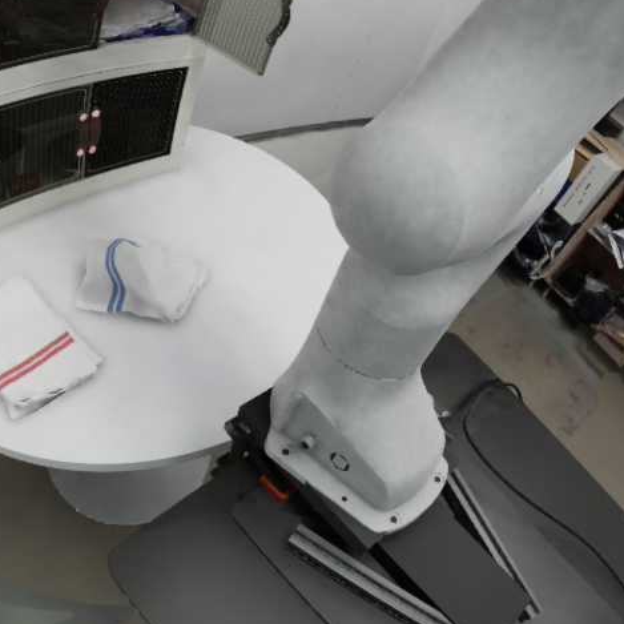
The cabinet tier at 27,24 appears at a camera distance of 71.6 centimeters.
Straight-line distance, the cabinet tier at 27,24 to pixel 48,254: 39.7 centimeters.
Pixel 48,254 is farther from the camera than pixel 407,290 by 50.2 centimeters.
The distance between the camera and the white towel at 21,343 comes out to 78.3 centimeters.
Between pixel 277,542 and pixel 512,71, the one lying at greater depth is pixel 277,542.
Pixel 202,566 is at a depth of 51.9 centimeters.
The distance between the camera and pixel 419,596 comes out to 52.5 centimeters.
